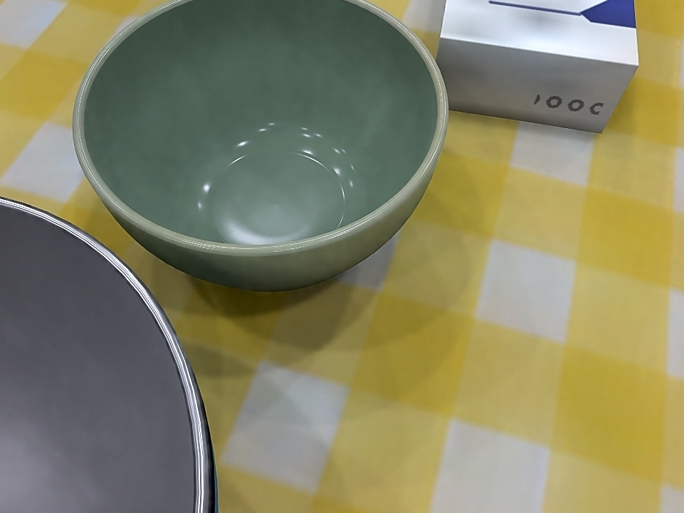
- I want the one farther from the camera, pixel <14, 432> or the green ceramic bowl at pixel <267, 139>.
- The green ceramic bowl at pixel <267, 139>.
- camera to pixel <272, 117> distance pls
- About 20.2 cm.
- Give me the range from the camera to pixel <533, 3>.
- About 20.4 cm.
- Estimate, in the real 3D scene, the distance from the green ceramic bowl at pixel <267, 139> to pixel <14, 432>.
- About 11.4 cm.
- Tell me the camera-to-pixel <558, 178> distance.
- About 20.5 cm.
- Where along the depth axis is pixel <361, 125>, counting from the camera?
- About 19.3 cm.
